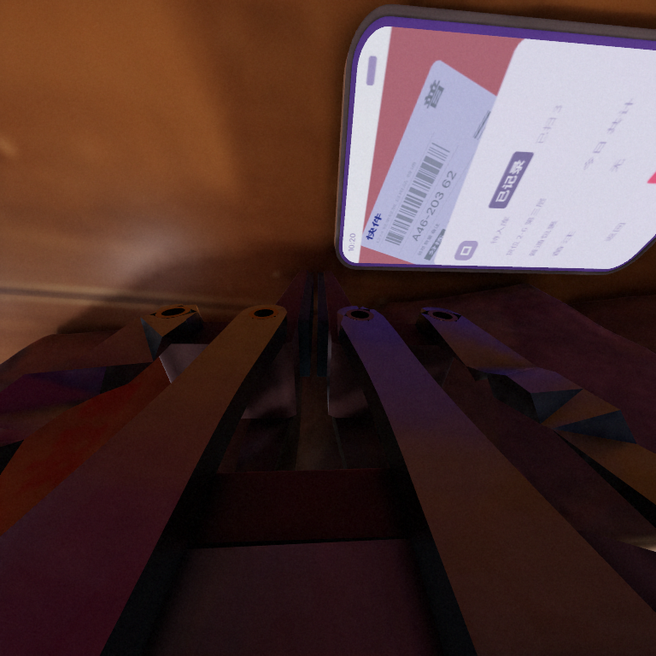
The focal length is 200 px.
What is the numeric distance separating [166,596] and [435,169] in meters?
0.12

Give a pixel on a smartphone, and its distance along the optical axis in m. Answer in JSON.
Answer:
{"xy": [541, 155], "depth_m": 0.079}

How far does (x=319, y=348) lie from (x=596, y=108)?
0.13 meters

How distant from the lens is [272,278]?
0.12 m

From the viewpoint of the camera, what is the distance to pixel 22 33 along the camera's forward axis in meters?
0.06

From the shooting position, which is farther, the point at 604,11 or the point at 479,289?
the point at 479,289

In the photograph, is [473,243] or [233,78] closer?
[233,78]

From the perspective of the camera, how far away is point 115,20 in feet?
0.20

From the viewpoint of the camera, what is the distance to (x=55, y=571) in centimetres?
1.1

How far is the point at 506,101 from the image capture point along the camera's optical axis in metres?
0.07

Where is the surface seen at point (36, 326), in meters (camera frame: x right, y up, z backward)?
(-0.196, 0.001, -0.134)

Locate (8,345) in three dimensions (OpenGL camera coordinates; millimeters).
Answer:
(-230, -13, -144)

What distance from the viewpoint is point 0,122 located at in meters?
0.07

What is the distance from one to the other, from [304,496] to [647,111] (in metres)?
0.16

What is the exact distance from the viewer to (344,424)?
0.05 meters

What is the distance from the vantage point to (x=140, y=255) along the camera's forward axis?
0.11 m

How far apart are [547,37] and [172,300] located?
0.624 feet

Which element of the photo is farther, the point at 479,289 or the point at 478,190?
the point at 479,289
